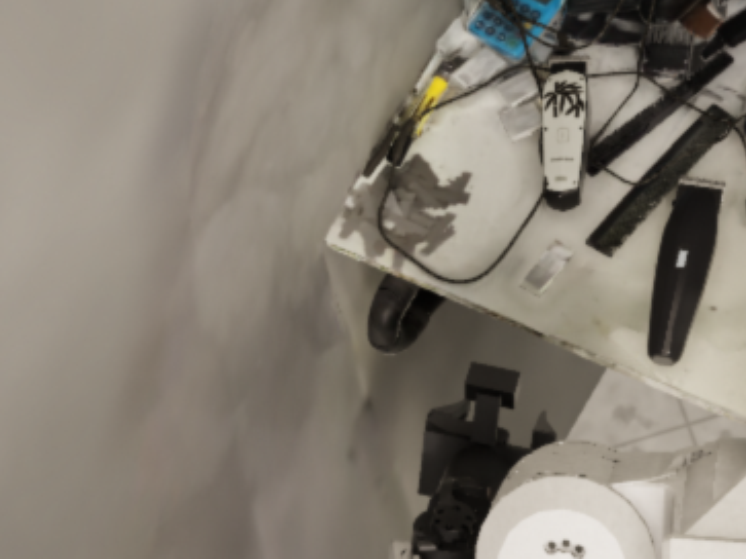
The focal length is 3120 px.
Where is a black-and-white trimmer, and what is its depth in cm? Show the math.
Pixel: (557, 89)
Opposite edges: (542, 132), (589, 132)
Size in pixels = 589 - 542 = 47 px
Actual size ≈ 4.4 cm
Distance from the camera = focal length * actual size / size in pixels = 3120 * 4.4 / 47 = 292.1 cm
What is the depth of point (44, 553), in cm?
258.1
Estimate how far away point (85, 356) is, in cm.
250.5
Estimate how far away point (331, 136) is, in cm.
281.0
